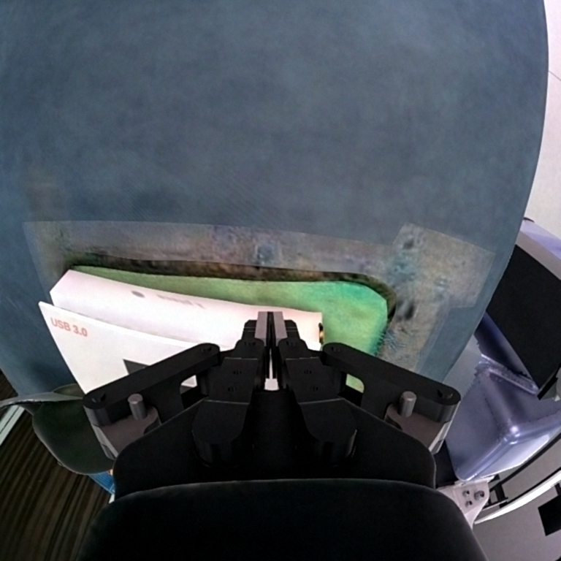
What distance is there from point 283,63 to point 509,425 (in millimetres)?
540

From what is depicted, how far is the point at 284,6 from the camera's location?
9.8 cm

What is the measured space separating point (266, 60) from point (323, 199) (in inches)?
3.41

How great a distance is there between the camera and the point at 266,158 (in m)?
0.15

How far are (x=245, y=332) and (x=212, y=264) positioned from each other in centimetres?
6.2

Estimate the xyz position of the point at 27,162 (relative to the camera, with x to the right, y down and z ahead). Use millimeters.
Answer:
(-203, -95, 143)

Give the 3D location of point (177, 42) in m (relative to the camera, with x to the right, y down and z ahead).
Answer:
(-0.058, -0.134, 0.109)

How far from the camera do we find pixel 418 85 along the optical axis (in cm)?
11.5

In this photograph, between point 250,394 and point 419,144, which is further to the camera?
point 419,144

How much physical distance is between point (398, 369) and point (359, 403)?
23 millimetres

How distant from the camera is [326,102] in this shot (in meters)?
0.13

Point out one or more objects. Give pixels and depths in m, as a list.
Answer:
- green cloth (353,317): 0.196 m

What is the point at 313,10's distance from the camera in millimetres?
98

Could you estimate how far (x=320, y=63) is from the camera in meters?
0.12

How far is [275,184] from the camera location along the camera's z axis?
153 millimetres

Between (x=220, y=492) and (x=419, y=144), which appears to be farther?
(x=419, y=144)

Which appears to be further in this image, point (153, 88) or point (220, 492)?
point (153, 88)

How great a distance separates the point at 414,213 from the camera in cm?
15.5
